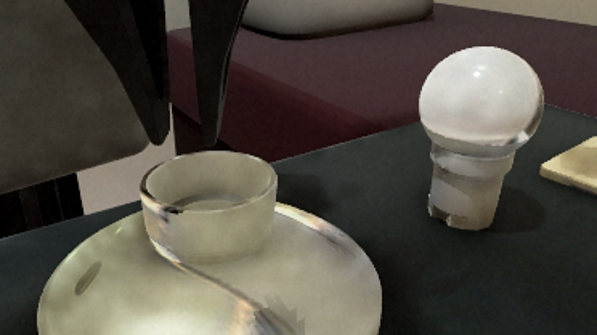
Q1. Please compare the white ceiling lamp holder at (198, 306) and the light bulb at (474, 100) and say which is nearer to the camera.
A1. white ceiling lamp holder

Q2. Does the spot at (7, 104) appear deeper in the image than the spot at (384, 262)? Answer yes or no.
A2. Yes.

Q3. I'm trying to tell which is farther from the camera, the beige lamp socket at (479, 181) or the spot at (140, 265).
A3. beige lamp socket at (479, 181)

Q4. Is the spot at (198, 193) further away from the camera than the spot at (150, 295)? Answer yes or no.
A4. Yes.

Q5. I want to know how far the beige lamp socket at (479, 181) is from the light bulb at (474, 100). In cm, please.
A5. 4.5

Q6. What depth does the camera see the spot at (5, 15) at? In cm, please.
A6. 28.5

Q7. Give the depth of the spot at (316, 258) relative to the camera. In cm, please.
A7. 20.8

